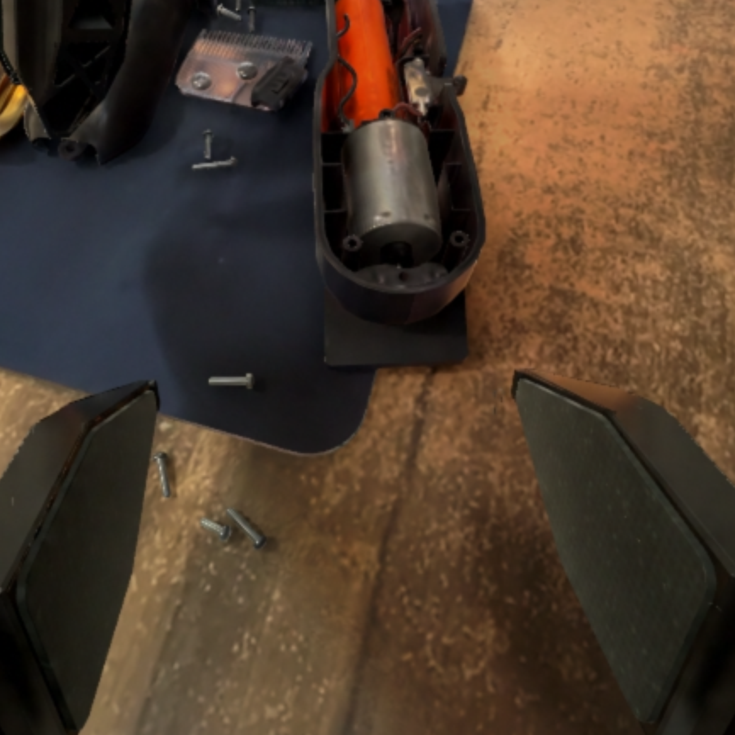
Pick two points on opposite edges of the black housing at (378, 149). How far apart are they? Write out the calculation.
Real size ≈ 4.7 cm
Edges: (314, 149), (471, 149)
Apparent size = 471 - 314 = 157 px
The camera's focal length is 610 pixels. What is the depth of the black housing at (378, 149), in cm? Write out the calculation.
Depth = focal length * real size / apparent size = 610 * 4.7 / 157 = 18.3 cm
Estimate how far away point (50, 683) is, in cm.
6.5
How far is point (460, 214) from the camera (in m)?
0.180
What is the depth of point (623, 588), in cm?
7.2
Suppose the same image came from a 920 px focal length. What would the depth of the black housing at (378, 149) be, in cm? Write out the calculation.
Depth = focal length * real size / apparent size = 920 * 4.7 / 157 = 27.5 cm
